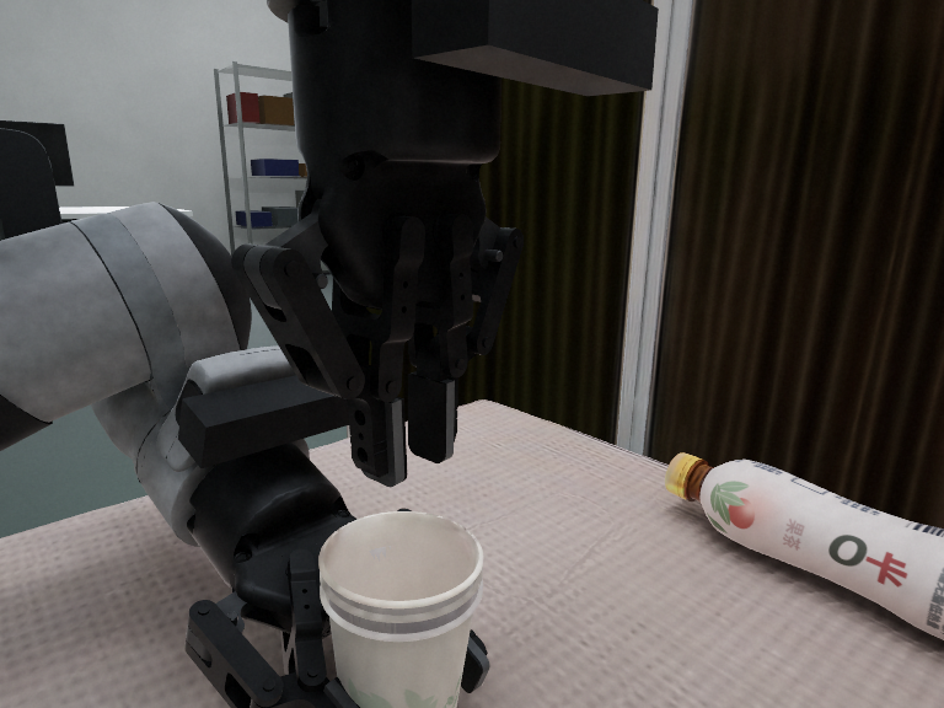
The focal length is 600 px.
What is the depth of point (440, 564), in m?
0.300
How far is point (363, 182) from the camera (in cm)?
20.3
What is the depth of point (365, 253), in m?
0.209
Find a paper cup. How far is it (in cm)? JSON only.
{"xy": [434, 575], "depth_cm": 30.2}
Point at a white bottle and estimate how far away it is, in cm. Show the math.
Pixel: (875, 553)
Endpoints: (808, 571), (843, 497)
Span in the image = sqrt((843 - 808)^2 + (571 - 497)^2) = 82 px
Actual span ≈ 5.5 cm
Distance from the camera = focal length * actual span / span in the image = 600 * 5.5 / 82 = 40.2 cm
